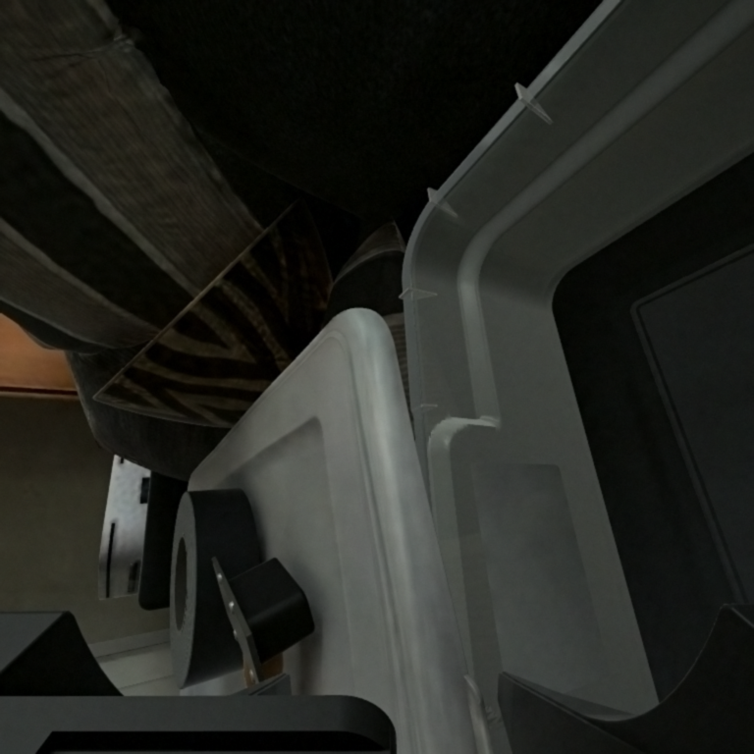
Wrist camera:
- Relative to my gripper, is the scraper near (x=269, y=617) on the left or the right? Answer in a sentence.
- To center on the scraper near (x=269, y=617), the arm must translate left.
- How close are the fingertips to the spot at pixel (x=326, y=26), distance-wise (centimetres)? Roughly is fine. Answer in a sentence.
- From the end effector fingertips to the spot at pixel (x=326, y=26) it is 34 centimetres.
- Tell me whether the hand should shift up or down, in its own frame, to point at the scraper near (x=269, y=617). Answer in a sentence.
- In the end effector's frame, pointing straight at the scraper near (x=269, y=617) requires the gripper to move down.
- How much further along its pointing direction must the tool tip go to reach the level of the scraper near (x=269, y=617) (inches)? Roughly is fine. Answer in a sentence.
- The forward distance from the fingertips along the approach axis to the scraper near (x=269, y=617) is 3 inches.
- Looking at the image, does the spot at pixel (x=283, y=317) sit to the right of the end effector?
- No.
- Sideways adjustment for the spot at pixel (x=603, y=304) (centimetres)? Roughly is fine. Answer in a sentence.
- The horizontal offset in the image from the tool tip to the spot at pixel (x=603, y=304) is 14 centimetres right.
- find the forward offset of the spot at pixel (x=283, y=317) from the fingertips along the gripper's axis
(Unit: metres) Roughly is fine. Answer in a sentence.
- To be level with the spot at pixel (x=283, y=317), the gripper must still advance 0.26 metres.
